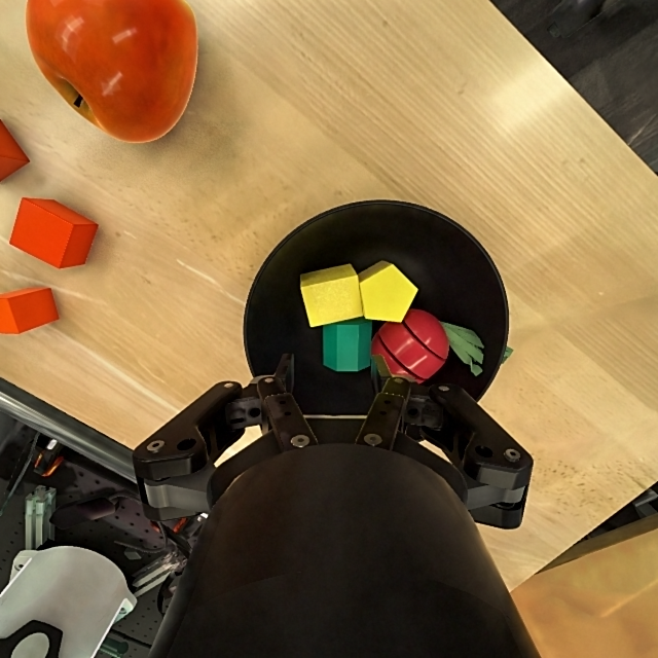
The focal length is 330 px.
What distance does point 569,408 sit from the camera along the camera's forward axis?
0.994 ft

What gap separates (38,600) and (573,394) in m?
0.673

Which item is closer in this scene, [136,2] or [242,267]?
[136,2]

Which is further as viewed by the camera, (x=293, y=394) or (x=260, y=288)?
(x=293, y=394)

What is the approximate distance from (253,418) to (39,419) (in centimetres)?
31.7

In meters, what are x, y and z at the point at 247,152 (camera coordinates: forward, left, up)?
(0.239, 0.059, 0.128)

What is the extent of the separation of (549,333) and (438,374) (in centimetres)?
10.7

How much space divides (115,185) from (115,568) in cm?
54.8

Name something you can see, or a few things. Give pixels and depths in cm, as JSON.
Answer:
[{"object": "yellow block", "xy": [324, 293], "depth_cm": 22.5}, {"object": "red block", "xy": [39, 311], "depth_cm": 26.1}]

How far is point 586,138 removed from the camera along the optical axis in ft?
0.769

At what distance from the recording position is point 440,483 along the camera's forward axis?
78 mm

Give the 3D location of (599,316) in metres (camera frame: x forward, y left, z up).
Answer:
(0.275, -0.226, 0.011)

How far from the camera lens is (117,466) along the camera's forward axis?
0.353 meters

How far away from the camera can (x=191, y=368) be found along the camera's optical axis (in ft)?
0.962

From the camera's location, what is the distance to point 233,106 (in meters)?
0.230

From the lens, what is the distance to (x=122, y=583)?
49.9cm

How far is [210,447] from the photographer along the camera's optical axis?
14.0 centimetres

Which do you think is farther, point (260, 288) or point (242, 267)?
point (242, 267)
